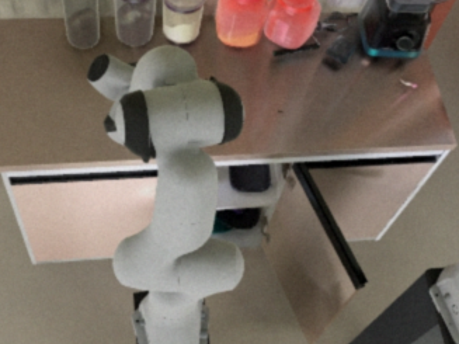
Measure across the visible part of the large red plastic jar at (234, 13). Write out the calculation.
Actual size ≈ 14.3 cm
Edges: (216, 9), (265, 21)
Apparent size = sqrt((265 - 216)^2 + (21 - 9)^2) = 50 px
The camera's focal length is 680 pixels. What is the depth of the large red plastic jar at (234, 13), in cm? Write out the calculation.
Distance from the camera = focal length * actual size / apparent size = 680 * 14.3 / 50 = 194.5 cm
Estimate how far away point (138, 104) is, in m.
1.09
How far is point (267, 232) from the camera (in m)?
2.33
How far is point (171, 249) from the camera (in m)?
1.21
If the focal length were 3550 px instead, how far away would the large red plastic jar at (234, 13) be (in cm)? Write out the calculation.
Distance from the camera = focal length * actual size / apparent size = 3550 * 14.3 / 50 = 1015.3 cm
